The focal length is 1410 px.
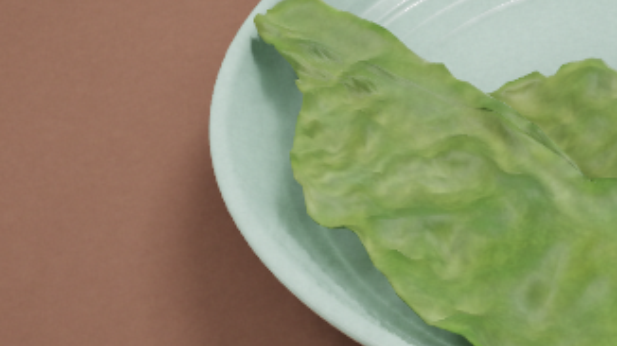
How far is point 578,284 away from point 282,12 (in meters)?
0.102

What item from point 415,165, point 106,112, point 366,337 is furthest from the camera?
point 106,112

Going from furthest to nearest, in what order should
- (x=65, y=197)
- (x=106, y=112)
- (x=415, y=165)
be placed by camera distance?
(x=106, y=112) > (x=65, y=197) > (x=415, y=165)

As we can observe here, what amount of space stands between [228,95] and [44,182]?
0.185 ft

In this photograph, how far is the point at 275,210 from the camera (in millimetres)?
277

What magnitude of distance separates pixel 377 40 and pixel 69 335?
0.091 metres

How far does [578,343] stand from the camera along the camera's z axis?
239 millimetres

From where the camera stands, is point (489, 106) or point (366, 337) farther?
point (489, 106)

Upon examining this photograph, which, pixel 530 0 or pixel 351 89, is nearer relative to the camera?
pixel 351 89

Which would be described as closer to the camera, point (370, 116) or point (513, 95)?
point (370, 116)

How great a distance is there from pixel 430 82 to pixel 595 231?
5.3 centimetres

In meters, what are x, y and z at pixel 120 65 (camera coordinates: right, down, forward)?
(-0.049, -0.028, 0.362)

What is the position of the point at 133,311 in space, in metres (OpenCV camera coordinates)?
(-0.036, 0.028, 0.287)

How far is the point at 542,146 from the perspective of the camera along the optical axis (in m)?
0.274

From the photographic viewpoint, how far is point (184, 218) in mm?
309

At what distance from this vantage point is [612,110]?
298 mm

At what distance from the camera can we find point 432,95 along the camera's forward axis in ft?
0.952

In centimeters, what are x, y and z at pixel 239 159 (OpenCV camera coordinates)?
(-1.4, -0.3, 28.3)

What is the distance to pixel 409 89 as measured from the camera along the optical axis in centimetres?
29.3

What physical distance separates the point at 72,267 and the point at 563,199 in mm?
106

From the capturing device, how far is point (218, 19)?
14.71 inches

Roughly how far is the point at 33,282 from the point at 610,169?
123mm

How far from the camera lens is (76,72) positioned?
14.26 inches
